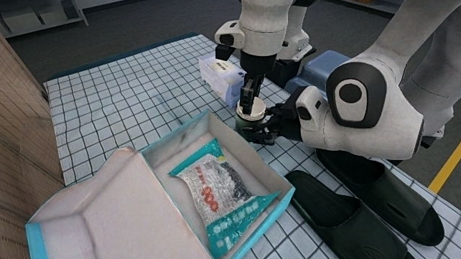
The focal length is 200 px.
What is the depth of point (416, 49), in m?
0.353
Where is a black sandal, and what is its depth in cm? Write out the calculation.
Pixel: (357, 237)
Edges: (334, 253), (374, 214)
Apparent span = sqrt((374 - 334)^2 + (253 - 214)^2) = 56 px
Real span ≈ 10.7 cm
Distance = focal length * real span / apparent span = 200 * 10.7 / 56 = 38.2 cm
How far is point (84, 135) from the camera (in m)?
0.603
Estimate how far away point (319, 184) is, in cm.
47.2
